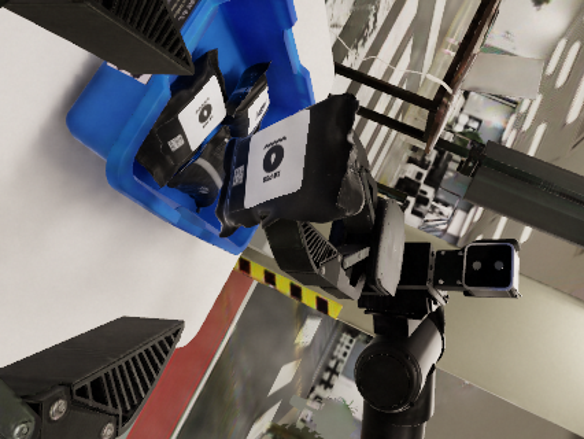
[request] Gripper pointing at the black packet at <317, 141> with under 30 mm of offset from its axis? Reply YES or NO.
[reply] NO
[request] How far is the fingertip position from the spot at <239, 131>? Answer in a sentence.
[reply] The separation between the fingertips and the spot at <239, 131> measures 358 mm.
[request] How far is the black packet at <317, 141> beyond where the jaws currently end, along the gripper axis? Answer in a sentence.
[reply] Along the tool axis, the black packet at <317, 141> sits beyond the tool tip by 68 mm.
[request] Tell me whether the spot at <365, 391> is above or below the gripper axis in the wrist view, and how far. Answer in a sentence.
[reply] In the end effector frame, the vertical misalignment between the approach axis and the spot at <365, 391> is 197 mm down.
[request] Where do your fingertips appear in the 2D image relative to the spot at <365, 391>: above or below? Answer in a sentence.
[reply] The fingertips appear above the spot at <365, 391> in the 2D image.
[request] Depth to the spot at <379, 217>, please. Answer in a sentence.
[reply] The depth of the spot at <379, 217> is 361 mm.
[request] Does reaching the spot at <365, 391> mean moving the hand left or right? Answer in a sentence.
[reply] To reach the spot at <365, 391>, the hand has to go right.
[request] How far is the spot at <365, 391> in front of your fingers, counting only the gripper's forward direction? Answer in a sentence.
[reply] Projected onto the approach axis, the distance from the fingertips to the spot at <365, 391> comes to 264 mm.
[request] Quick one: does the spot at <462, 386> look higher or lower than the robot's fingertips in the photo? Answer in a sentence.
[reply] The spot at <462, 386> is lower in the photo.
